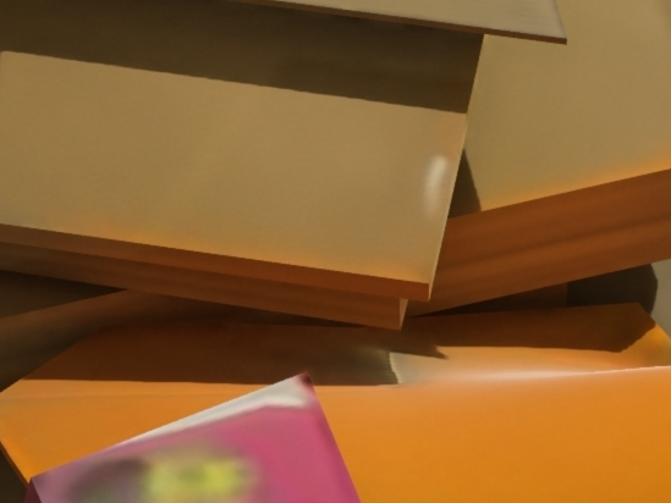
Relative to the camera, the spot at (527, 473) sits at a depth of 61 cm.
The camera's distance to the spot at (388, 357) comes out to 72 cm.
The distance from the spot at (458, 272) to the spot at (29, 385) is 12 cm.
